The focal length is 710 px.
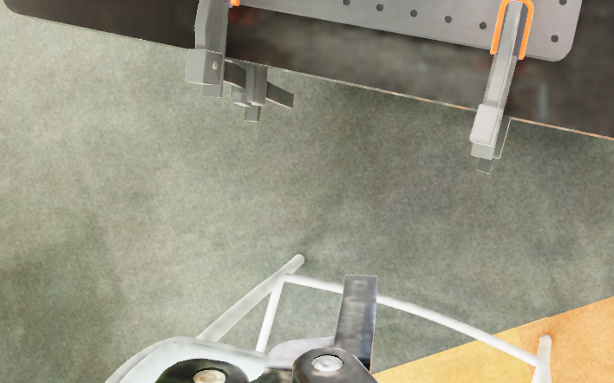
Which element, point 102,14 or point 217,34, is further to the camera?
point 102,14

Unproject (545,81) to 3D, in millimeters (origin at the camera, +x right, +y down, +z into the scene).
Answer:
(167, -78, 481)

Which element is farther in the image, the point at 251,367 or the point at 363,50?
the point at 251,367

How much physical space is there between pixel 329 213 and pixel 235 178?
0.192 metres

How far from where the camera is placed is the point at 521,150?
1.216 m

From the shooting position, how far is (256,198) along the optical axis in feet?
4.410

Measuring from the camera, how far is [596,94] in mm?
471

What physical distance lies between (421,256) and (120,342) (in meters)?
0.611

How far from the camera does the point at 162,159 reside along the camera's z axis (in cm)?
139.1

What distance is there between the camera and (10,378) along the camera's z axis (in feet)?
4.860

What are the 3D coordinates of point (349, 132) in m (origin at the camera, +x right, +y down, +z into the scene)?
(0.080, -0.109, 1.296)

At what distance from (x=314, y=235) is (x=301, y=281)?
0.161 metres

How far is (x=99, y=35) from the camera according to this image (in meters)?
1.421

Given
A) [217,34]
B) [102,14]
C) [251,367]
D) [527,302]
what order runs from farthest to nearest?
[527,302]
[251,367]
[102,14]
[217,34]

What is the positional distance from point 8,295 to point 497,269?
962 millimetres

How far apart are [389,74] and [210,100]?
2.928 feet

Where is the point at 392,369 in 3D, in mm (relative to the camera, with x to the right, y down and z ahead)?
(157, 324, 1282)

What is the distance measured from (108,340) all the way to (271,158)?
1.581 feet

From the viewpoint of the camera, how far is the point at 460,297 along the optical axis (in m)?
1.248

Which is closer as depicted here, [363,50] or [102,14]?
[363,50]

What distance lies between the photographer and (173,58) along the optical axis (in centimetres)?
138.3

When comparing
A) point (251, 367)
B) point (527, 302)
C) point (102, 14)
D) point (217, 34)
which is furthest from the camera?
point (527, 302)

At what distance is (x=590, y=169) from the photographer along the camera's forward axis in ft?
3.893
